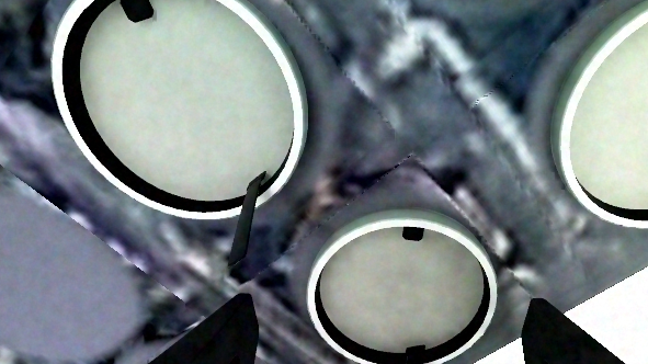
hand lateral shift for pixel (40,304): 97 mm left.
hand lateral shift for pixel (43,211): 85 mm left.
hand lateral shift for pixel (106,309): 79 mm left.
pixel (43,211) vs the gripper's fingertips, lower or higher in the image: Higher.
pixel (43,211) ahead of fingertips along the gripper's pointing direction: 12 mm.
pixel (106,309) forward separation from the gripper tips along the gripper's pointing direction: 9 mm.
